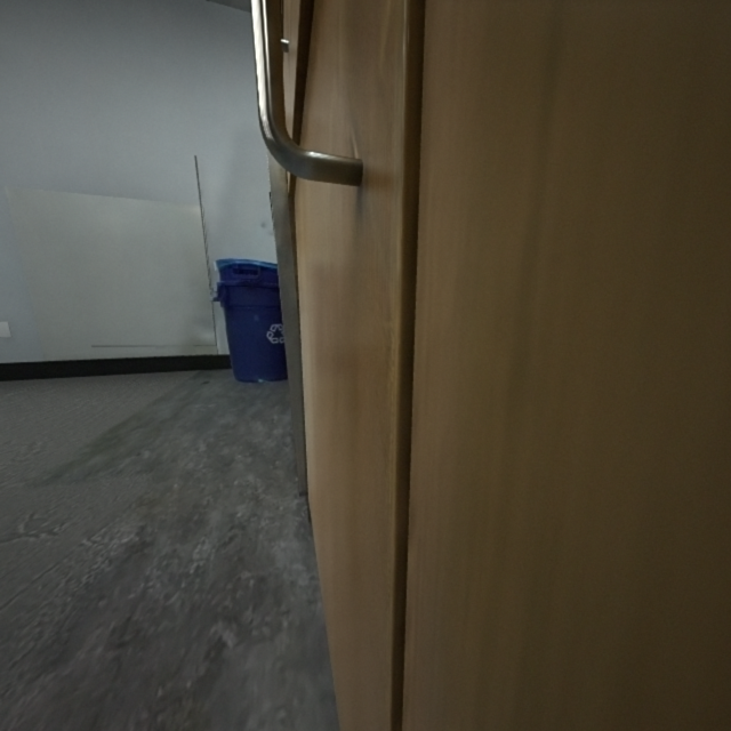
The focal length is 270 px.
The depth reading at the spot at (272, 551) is 23 inches.
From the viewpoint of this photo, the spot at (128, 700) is 14 inches away.
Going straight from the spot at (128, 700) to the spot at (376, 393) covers 23 inches.
